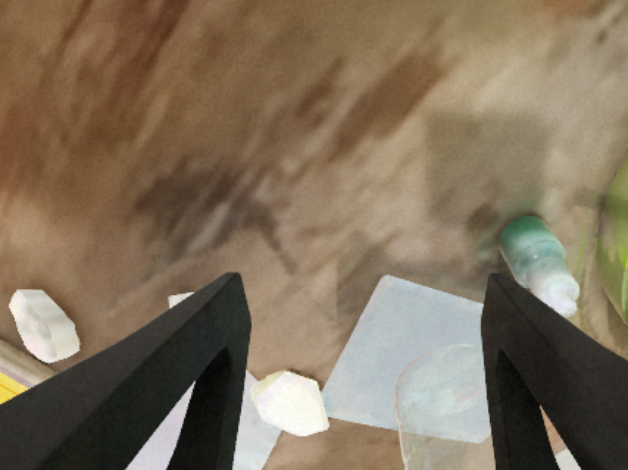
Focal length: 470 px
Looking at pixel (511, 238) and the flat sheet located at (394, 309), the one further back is the flat sheet located at (394, 309).
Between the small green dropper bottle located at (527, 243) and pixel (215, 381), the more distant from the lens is the small green dropper bottle located at (527, 243).
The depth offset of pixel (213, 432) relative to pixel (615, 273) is -99mm.
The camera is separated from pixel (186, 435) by 75mm.
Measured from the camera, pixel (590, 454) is 39mm away.
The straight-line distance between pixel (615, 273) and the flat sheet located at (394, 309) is 102mm.
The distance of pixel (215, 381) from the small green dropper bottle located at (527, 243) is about 138mm.
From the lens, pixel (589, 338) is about 52mm away.
